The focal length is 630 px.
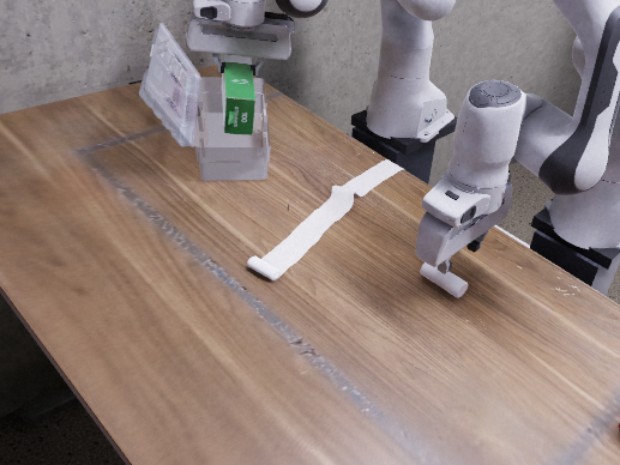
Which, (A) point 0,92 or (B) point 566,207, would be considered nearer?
(B) point 566,207

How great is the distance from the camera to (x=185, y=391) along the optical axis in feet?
2.87

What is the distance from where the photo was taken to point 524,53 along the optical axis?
2629 millimetres

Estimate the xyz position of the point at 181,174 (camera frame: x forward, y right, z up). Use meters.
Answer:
(1.273, -0.238, 0.113)

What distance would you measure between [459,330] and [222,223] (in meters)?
0.46

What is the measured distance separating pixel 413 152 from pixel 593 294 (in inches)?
21.42

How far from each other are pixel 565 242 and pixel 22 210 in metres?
0.96

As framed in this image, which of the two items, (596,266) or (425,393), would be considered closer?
(425,393)

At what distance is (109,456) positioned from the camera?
1772 millimetres

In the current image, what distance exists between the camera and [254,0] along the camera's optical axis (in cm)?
120.3

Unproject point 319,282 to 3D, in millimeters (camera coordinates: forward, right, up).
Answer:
(1042, 20, -80)

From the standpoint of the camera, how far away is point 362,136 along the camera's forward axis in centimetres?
143.6

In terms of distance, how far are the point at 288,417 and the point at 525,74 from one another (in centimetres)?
234.3

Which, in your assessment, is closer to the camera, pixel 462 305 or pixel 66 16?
pixel 462 305

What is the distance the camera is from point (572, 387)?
2.868 ft

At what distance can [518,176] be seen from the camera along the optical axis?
2.90 meters

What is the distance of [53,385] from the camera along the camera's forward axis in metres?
1.92

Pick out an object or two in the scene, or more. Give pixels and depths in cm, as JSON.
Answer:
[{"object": "clear plastic container", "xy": [172, 80], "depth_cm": 130.9}, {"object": "white bandage", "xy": [345, 199], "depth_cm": 120.5}]
